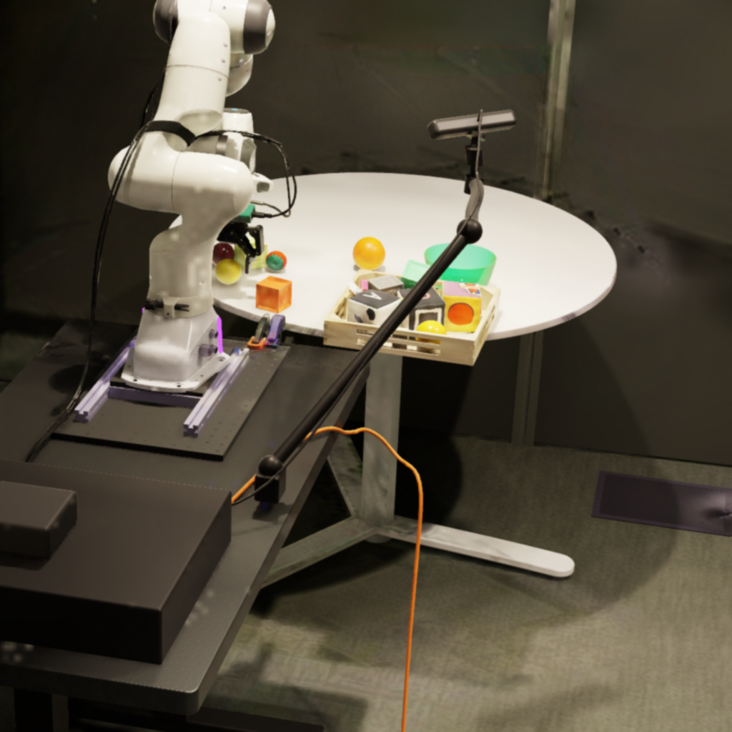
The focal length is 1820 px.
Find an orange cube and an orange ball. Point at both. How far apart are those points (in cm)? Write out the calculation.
Orange cube: at (279, 293), depth ≈ 368.5 cm
Orange ball: at (367, 256), depth ≈ 388.8 cm
Gap across the image ≈ 19.8 cm
Depth gap = 388.8 − 368.5 = 20.3 cm
Distance = √(gap across the image² + depth gap²) = √(19.8² + 20.3²) = 28.4 cm
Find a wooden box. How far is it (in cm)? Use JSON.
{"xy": [462, 353], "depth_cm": 350.0}
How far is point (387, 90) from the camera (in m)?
4.506
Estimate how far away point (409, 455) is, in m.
4.763
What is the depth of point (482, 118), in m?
3.277
